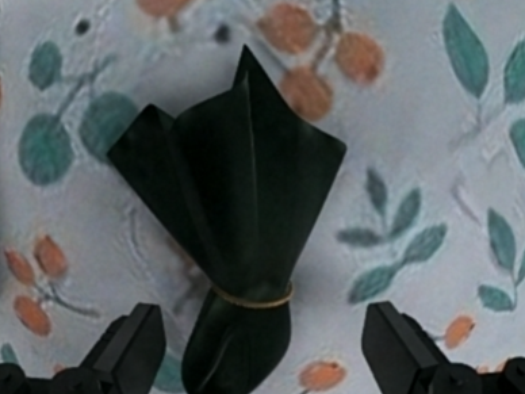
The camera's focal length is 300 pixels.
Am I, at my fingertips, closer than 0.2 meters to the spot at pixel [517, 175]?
yes
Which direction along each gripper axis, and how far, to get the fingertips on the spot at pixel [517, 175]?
right by 0.132 meters; up by 0.048 meters; forward by 0.029 meters
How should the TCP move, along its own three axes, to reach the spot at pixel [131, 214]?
left by 0.054 meters; up by 0.032 meters; forward by 0.029 meters
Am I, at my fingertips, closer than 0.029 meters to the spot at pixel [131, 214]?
no
